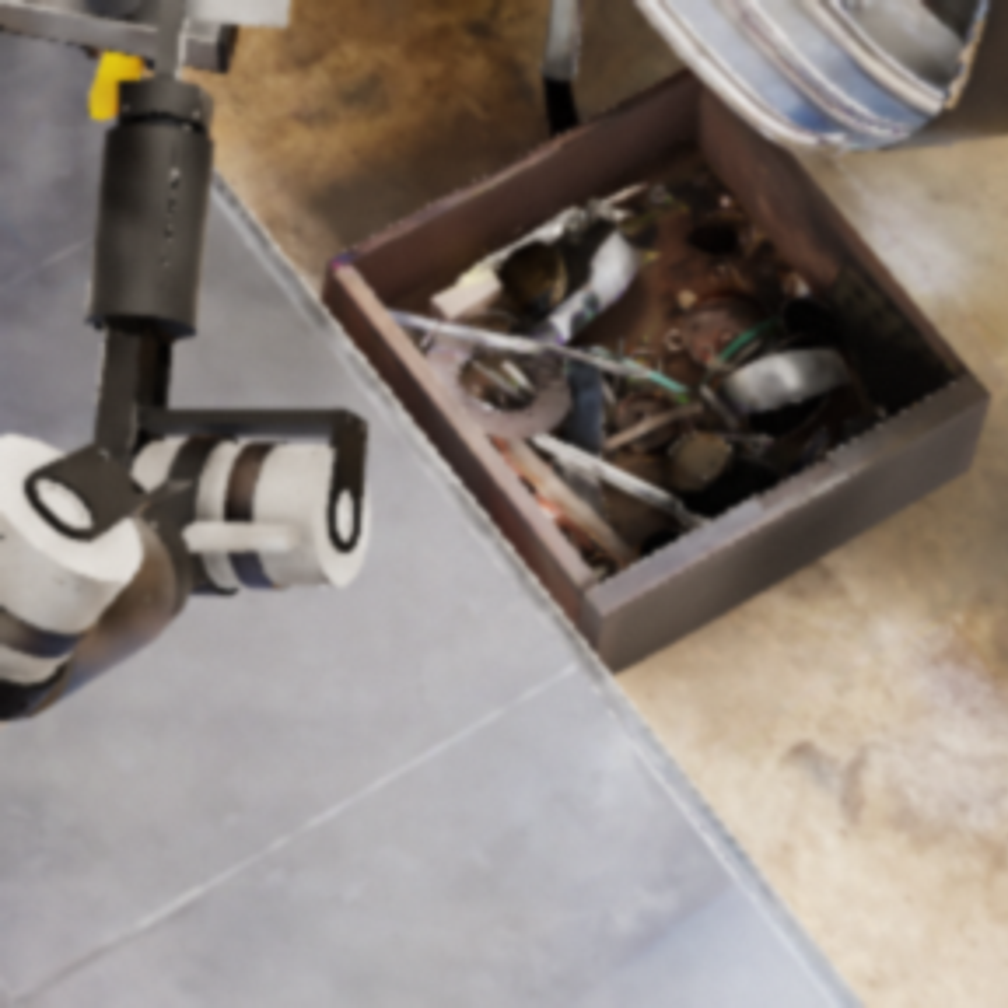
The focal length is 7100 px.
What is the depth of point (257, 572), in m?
3.887
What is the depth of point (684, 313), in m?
4.576
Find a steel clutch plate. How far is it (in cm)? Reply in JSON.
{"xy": [547, 404], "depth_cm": 451.0}
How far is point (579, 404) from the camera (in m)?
4.520
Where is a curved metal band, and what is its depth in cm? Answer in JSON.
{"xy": [785, 369], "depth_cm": 451.3}
